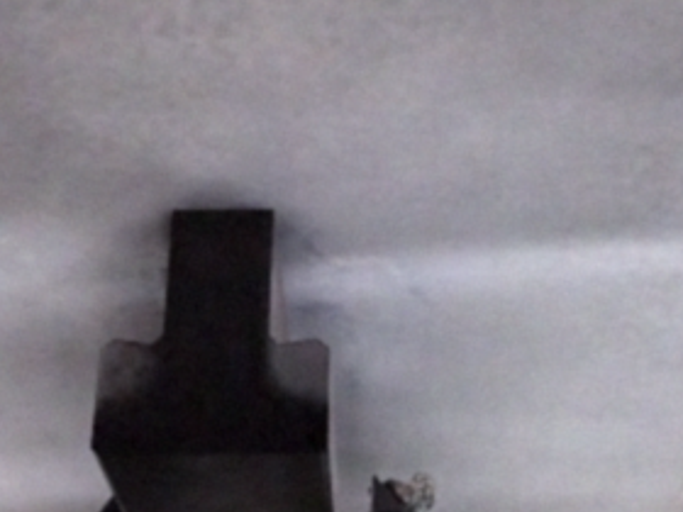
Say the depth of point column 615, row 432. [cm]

11.0

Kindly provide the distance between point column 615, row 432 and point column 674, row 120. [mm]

45

